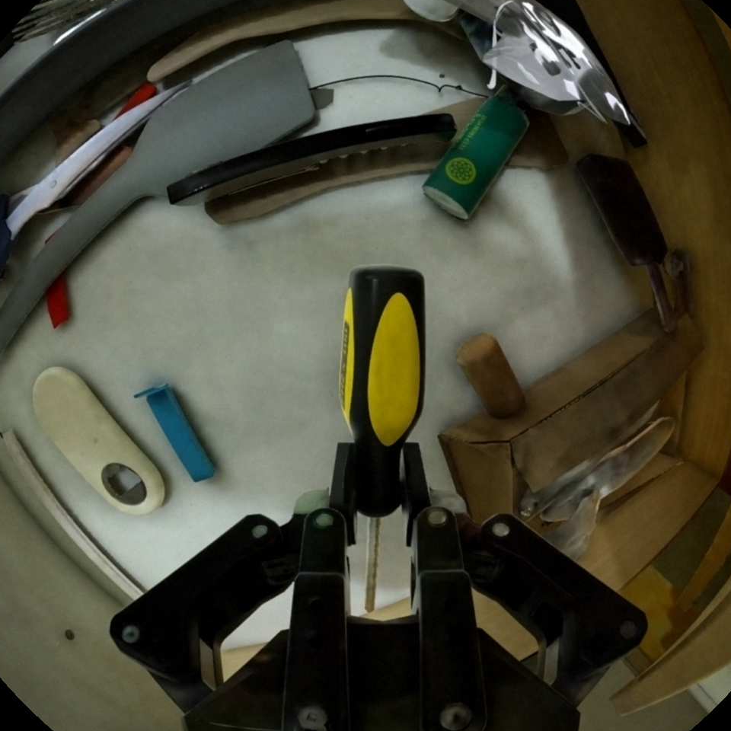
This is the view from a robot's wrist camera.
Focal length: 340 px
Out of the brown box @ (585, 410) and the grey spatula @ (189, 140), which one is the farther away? brown box
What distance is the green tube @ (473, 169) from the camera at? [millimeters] 128
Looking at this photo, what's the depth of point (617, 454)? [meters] 0.183
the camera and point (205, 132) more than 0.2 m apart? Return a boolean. false
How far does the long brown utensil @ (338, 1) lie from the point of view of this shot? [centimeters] 9.7
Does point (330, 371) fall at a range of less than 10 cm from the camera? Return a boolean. false
